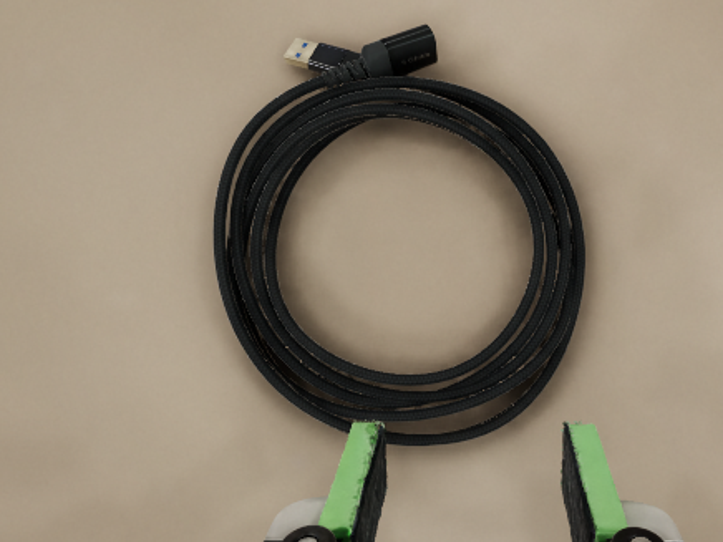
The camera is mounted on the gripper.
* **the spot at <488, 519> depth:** 21.2 cm
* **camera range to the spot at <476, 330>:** 22.5 cm
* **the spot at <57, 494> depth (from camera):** 25.3 cm
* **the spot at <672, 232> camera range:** 21.2 cm
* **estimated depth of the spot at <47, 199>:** 27.6 cm
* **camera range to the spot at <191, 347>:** 25.1 cm
